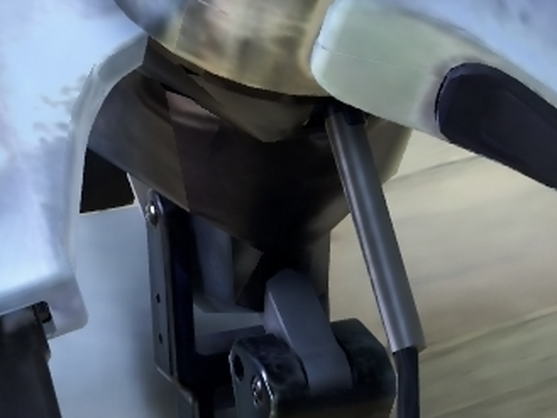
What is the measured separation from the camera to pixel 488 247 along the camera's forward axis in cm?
92.3

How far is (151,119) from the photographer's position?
2.433ft

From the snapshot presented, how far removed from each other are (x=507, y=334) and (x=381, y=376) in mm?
150

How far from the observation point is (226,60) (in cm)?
70.4

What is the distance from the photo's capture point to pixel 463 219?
3.050ft

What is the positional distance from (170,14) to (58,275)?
0.192ft

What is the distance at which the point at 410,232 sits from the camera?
3.045ft

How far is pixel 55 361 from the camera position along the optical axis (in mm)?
819

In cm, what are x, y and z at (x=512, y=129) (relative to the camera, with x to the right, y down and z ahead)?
(4.2, -1.4, 69.9)

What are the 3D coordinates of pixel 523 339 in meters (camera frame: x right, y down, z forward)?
(0.057, 0.030, 0.904)

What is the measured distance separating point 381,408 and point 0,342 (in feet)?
0.37

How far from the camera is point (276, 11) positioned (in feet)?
2.26

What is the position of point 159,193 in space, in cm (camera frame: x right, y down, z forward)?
(-2.4, -0.3, 78.5)

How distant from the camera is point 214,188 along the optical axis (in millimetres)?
749

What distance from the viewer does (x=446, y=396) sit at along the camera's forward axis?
0.90 metres
